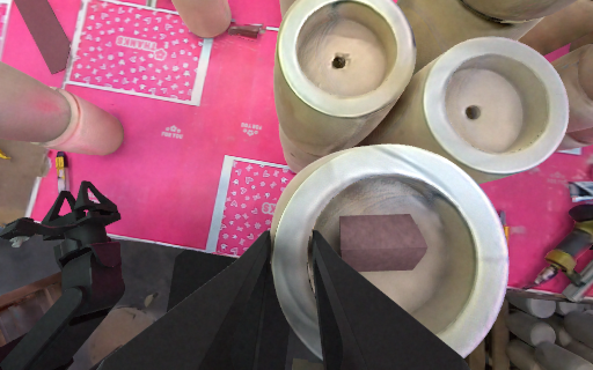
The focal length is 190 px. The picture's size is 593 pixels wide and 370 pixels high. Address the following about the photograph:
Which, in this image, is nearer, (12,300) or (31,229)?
(31,229)

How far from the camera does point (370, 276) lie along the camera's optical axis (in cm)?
11.3

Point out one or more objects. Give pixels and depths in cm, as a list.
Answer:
- pale cylinder [82, 134]: 44.2 cm
- long dark brown strip [56, 59]: 56.1 cm

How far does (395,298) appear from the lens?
11.3cm

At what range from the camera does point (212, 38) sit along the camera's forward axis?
0.572m

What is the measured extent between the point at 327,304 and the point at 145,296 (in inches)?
61.45

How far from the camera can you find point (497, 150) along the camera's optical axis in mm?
175

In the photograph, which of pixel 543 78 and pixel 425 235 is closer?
pixel 425 235

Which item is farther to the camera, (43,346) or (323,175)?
(43,346)

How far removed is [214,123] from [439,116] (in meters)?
0.551

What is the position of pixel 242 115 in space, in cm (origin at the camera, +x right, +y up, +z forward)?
(-16.0, 20.8, 55.7)

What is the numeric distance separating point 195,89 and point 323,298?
0.663m

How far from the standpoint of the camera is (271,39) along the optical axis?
573 millimetres

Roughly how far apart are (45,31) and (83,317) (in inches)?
32.65

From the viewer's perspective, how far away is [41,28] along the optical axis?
56.8 cm

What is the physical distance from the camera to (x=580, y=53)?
31.0cm

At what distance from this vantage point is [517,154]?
157 millimetres

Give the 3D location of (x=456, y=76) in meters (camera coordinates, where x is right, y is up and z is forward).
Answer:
(0.154, 0.104, 0.179)
